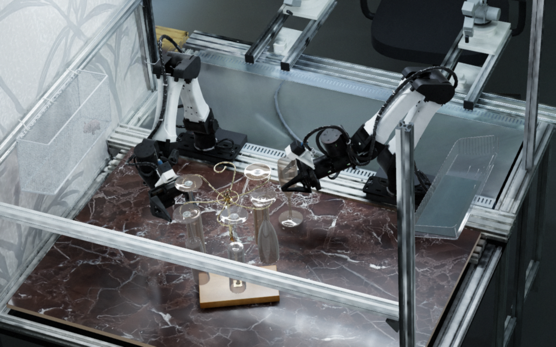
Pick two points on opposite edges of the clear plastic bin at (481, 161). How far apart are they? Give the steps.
Actual size: about 12.0 cm
Opposite edges: (436, 175), (478, 199)
Apparent size = sqrt((478 - 436)^2 + (199 - 175)^2) = 48 px
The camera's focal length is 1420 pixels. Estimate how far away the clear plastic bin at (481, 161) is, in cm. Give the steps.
Depth = focal length * actual size / apparent size = 1420 * 12.0 / 48 = 355.0 cm
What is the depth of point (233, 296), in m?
3.75
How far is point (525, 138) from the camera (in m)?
4.03
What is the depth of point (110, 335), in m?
3.71
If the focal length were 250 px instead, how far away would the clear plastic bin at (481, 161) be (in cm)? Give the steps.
Depth = focal length * actual size / apparent size = 250 * 12.0 / 48 = 62.5 cm
